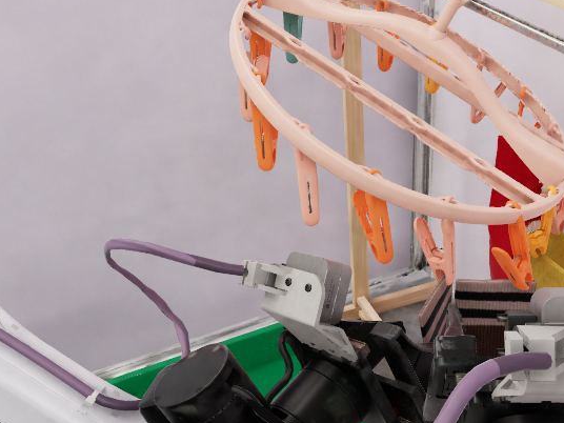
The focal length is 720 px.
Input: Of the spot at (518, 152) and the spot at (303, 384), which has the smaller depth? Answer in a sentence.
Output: Weighing the spot at (518, 152) against the spot at (303, 384) for camera distance, the nearer is the spot at (303, 384).
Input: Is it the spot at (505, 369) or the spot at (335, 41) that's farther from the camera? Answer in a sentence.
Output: Comparing how far the spot at (505, 369) and the spot at (335, 41) are from the camera, the farther is the spot at (335, 41).
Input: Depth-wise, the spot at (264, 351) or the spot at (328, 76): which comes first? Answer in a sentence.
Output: Out of the spot at (264, 351) and the spot at (328, 76), closest to the camera is the spot at (328, 76).
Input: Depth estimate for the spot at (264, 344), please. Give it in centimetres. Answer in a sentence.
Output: The distance from the camera to the spot at (264, 344) is 102.1 centimetres.
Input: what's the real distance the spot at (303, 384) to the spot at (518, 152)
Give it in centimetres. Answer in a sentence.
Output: The actual distance between the spot at (303, 384) and the spot at (518, 152) is close to 28.0 centimetres.
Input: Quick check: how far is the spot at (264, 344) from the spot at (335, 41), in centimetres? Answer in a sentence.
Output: A string stretched from the spot at (264, 344) to the spot at (335, 41) would measure 45.8 centimetres.
